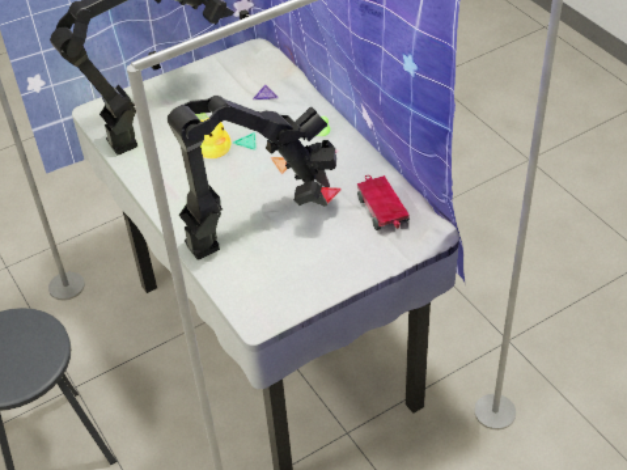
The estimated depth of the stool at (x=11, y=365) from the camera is 2.57 meters.
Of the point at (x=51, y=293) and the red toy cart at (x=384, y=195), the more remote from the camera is the point at (x=51, y=293).
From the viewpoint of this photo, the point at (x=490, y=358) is 3.09 meters away.
